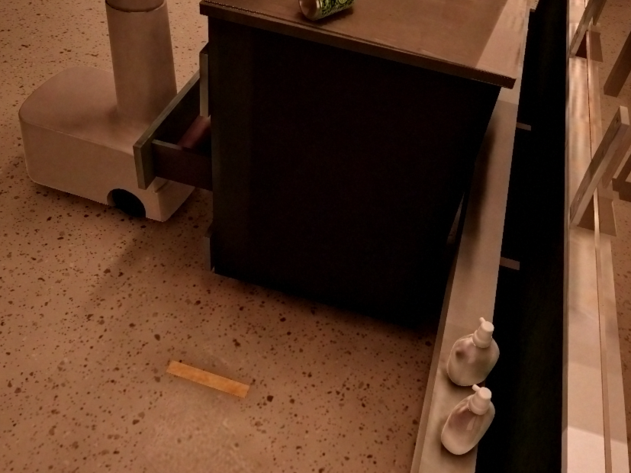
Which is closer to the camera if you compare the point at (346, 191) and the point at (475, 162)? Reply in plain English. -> The point at (346, 191) sits closer.
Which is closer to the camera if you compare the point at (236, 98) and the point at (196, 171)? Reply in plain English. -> The point at (236, 98) sits closer.
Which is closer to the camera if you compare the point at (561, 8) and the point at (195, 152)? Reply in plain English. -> The point at (195, 152) sits closer.
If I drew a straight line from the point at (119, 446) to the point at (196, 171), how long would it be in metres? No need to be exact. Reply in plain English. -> Somewhere around 0.7 metres.
